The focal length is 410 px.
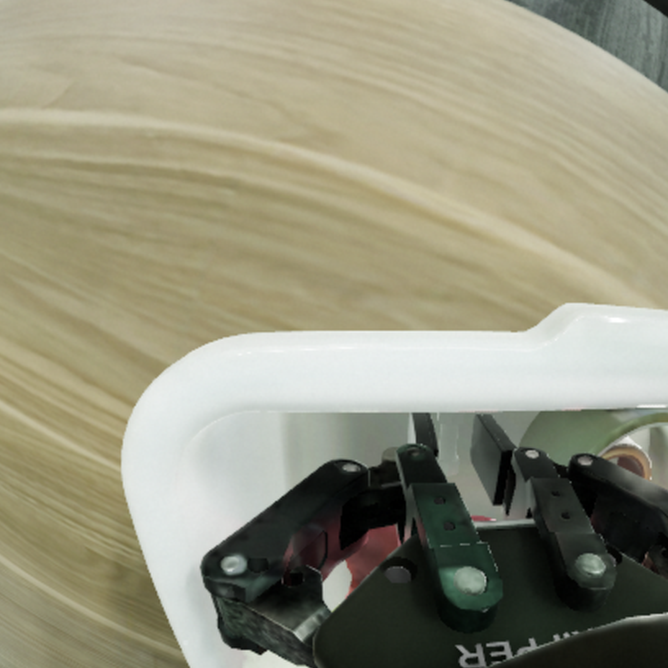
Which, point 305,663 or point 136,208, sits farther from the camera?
point 136,208

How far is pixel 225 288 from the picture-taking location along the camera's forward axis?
0.562 ft

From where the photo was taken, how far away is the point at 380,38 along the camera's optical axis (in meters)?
0.145

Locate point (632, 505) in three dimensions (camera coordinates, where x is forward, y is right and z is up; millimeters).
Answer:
(87, 84, -45)

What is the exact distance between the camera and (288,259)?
0.547 feet

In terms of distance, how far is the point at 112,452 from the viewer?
0.634 ft

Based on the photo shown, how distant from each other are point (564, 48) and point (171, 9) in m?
0.180

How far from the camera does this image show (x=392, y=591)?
69 millimetres

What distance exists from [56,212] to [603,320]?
0.225 meters

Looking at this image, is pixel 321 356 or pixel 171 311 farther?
pixel 171 311

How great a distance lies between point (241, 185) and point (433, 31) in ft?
0.348

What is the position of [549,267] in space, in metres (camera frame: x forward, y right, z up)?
(0.157, 0.090, 0.030)

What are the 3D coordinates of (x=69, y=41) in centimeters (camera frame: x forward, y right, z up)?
(15.3, -14.1, 16.2)

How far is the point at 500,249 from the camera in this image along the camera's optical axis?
158 millimetres

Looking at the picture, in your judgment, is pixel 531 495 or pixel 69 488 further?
pixel 69 488

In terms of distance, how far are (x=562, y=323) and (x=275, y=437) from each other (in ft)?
0.401

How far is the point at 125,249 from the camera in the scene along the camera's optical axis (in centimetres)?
17.2

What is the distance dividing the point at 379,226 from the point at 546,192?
0.238 ft

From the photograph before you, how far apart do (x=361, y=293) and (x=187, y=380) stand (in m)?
0.103

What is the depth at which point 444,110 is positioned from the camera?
0.149m

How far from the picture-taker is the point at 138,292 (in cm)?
17.5

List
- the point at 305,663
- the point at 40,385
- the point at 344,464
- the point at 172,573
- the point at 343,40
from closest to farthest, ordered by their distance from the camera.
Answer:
1. the point at 305,663
2. the point at 172,573
3. the point at 344,464
4. the point at 343,40
5. the point at 40,385

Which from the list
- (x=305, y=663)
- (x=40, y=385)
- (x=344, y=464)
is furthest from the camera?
(x=40, y=385)
